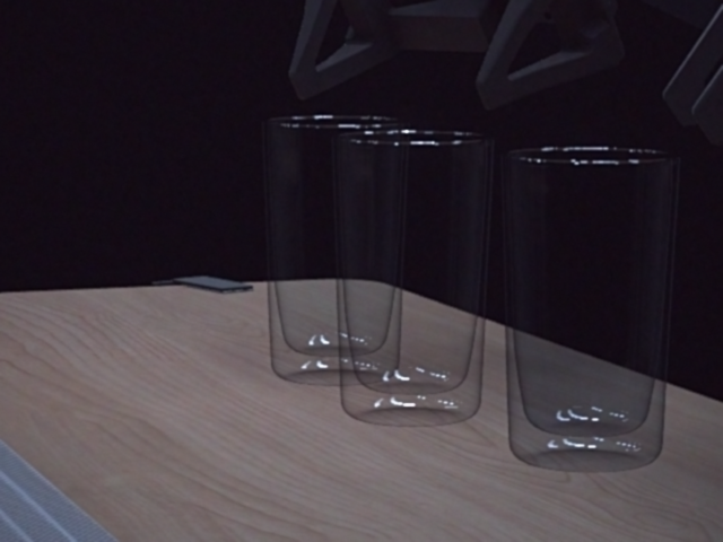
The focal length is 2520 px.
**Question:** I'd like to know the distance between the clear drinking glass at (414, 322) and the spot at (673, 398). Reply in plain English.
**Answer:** It's about 140 millimeters.

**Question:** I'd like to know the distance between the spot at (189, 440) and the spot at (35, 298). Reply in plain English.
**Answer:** It's about 405 millimeters.

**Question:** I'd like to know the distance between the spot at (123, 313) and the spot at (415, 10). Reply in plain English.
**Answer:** It's about 229 millimeters.

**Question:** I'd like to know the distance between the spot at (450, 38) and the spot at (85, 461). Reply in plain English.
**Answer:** It's about 346 millimeters.

